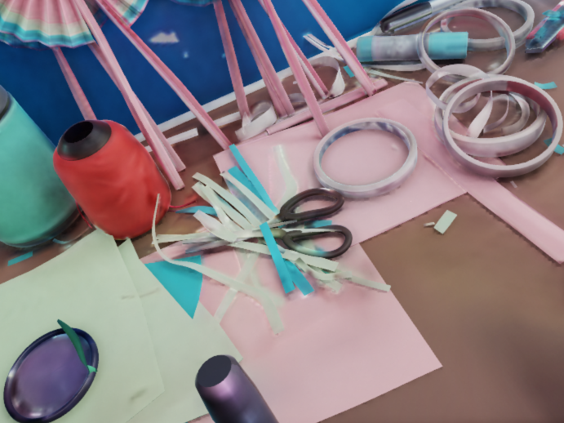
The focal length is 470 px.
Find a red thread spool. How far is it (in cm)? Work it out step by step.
Position in the image: (102, 189)
Opposite edges: (76, 202), (147, 150)
Size in pixels = √((147 - 76)² + (202 - 150)²) = 88 px
Physical size ≈ 7.0 cm
Depth = focal length × physical size / size in pixels = 470 × 7.0 / 88 = 37.4 cm
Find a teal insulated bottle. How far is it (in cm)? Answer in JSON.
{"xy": [31, 191], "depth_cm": 39.9}
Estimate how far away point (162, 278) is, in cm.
37.8
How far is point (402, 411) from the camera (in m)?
0.278
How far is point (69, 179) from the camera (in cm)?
36.1
